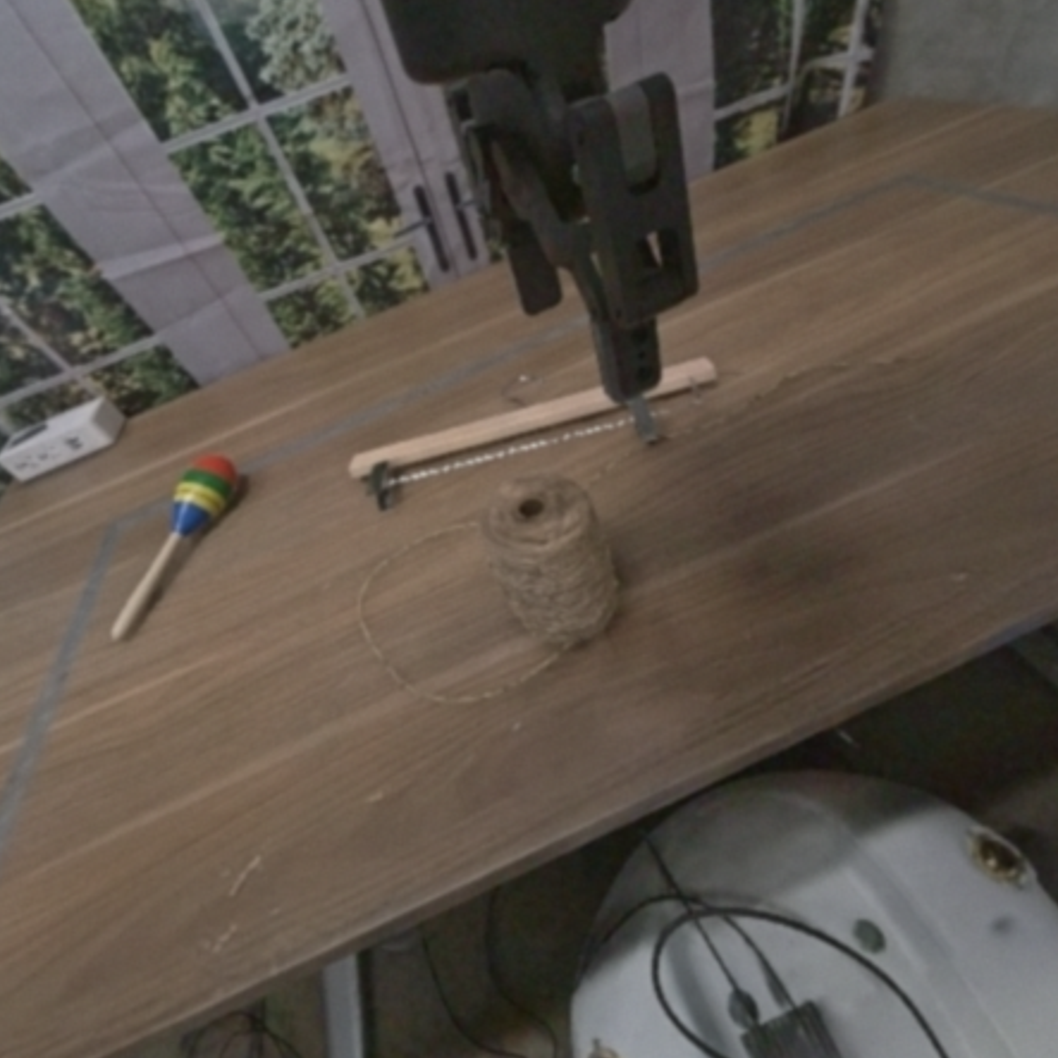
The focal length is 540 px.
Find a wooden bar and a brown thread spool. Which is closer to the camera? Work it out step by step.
Wooden bar: pixel (693, 373), depth ≈ 48.0 cm
Brown thread spool: pixel (536, 529), depth ≈ 29.5 cm
Comparison: 29.5 < 48.0
Closer: brown thread spool
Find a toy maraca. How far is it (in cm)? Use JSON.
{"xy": [194, 493], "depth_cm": 53.4}
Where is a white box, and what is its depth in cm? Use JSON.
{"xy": [48, 450], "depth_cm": 73.5}
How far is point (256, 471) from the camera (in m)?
0.606
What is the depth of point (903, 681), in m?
0.291
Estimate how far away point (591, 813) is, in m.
0.281
